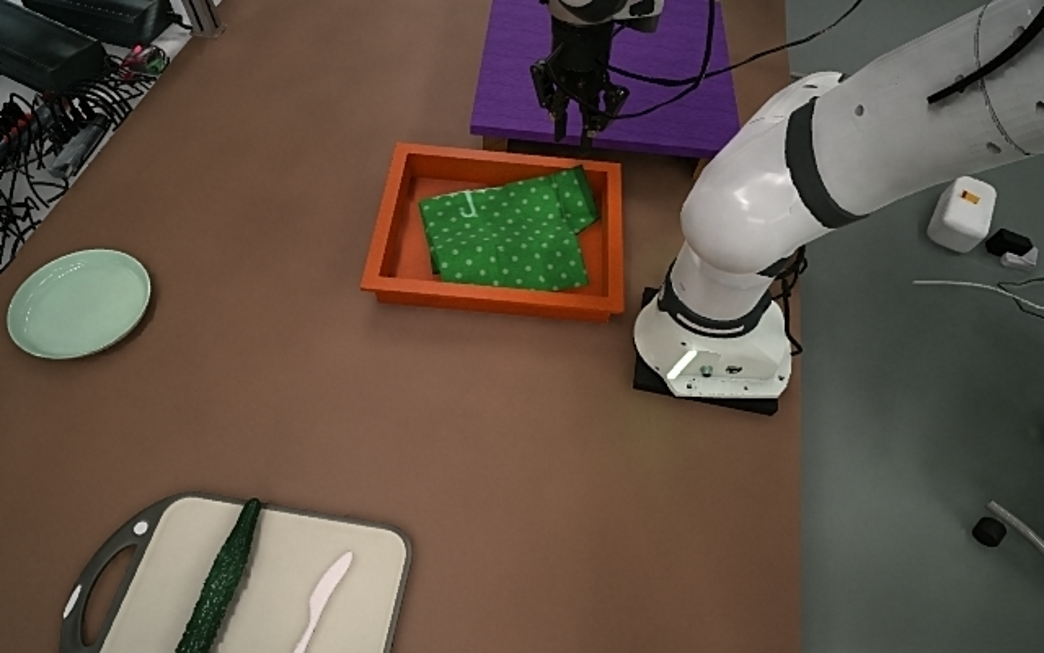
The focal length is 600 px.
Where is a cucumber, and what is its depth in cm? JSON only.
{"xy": [216, 598], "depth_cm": 65.5}
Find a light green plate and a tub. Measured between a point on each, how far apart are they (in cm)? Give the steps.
Light green plate: pixel (93, 289), depth ≈ 88.4 cm
Tub: pixel (393, 257), depth ≈ 94.6 cm
Gap in the image plane ≈ 43.1 cm
Depth gap = 94.6 − 88.4 = 6.2 cm
Total distance = √(gap in the image plane² + depth gap²) = √(43.1² + 6.2²) = 43.5 cm
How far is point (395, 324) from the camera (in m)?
0.889
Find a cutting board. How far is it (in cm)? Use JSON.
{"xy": [369, 622], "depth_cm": 67.8}
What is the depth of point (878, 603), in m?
1.412
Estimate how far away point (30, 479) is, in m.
0.745
